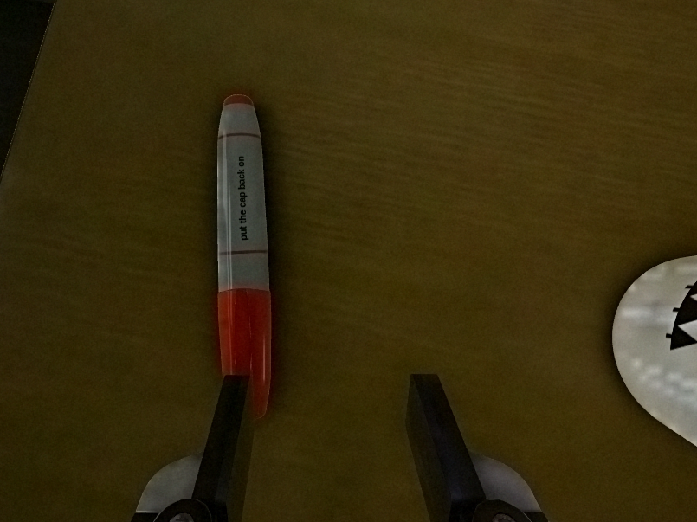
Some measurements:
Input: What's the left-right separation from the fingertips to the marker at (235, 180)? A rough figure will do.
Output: 4cm left
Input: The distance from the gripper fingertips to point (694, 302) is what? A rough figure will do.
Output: 13cm
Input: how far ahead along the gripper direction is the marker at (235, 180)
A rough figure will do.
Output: 7cm
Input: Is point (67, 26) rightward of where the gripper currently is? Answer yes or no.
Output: No
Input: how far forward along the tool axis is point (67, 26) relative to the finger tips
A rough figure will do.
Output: 12cm
